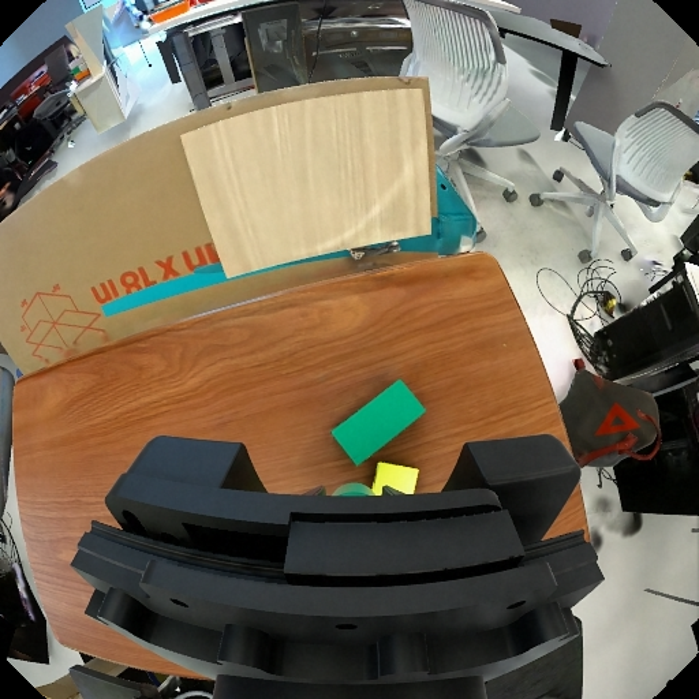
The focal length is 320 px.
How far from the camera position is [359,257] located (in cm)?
30.9

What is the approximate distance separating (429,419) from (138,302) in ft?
1.03

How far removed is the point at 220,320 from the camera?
0.27 m

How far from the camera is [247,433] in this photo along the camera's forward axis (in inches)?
9.16

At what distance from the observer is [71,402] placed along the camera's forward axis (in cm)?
23.9

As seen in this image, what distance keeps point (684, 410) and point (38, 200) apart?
136.6 centimetres

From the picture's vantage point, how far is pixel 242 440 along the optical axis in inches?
9.09

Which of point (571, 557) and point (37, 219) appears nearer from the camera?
point (571, 557)

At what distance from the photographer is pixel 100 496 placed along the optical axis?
8.26 inches

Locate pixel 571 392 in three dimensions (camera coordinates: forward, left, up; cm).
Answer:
(87.6, -73.7, -14.3)

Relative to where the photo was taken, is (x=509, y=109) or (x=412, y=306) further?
(x=509, y=109)

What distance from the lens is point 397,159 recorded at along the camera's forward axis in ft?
0.84

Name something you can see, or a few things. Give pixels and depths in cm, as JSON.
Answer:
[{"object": "grey bag", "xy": [608, 434], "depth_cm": 67.7}, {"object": "light grey chair", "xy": [635, 152], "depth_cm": 67.3}, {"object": "green arch block", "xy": [382, 419], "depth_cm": 20.7}, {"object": "light wooden board", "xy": [333, 197], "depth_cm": 27.2}]

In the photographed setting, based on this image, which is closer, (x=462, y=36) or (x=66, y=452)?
(x=66, y=452)

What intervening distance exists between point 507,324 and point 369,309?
0.410 feet

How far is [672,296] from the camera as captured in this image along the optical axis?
0.62 metres

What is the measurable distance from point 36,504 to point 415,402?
1.360ft

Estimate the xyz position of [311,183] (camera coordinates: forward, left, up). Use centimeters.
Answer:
(26.0, 3.4, 15.0)
